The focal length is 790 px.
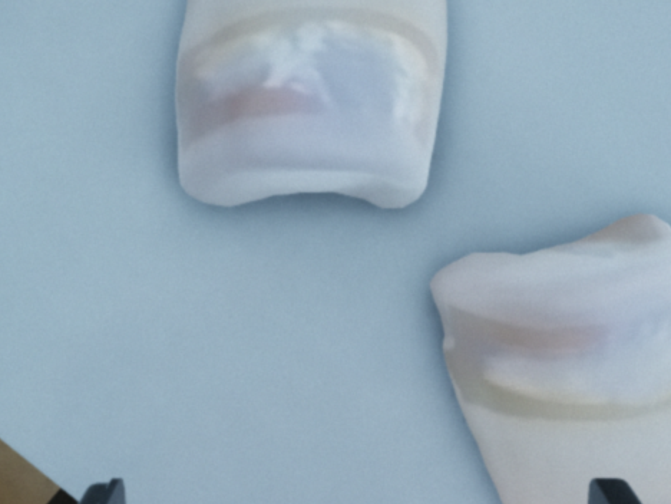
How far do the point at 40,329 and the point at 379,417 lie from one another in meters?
0.103

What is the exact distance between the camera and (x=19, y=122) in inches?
9.10

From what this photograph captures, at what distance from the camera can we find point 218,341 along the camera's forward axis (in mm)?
237

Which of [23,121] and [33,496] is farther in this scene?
[33,496]

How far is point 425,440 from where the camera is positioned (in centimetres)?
24.2

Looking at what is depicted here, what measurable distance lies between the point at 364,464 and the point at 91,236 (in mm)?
106

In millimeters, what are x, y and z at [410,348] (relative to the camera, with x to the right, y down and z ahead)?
(23, 29, 240)

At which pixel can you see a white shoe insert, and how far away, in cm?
(565, 359), 20.6 cm

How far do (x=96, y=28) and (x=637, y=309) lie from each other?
6.68 inches

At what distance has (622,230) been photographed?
23.8 centimetres

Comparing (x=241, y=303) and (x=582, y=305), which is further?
(x=241, y=303)

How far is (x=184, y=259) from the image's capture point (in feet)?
0.773

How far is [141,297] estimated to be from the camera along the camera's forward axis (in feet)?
0.772

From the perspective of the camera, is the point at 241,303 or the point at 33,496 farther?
the point at 33,496

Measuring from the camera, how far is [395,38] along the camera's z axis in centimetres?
21.3

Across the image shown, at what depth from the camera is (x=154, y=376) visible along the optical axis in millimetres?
237

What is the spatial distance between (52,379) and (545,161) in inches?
6.33

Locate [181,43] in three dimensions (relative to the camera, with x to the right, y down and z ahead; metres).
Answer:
(-0.045, -0.061, 0.229)
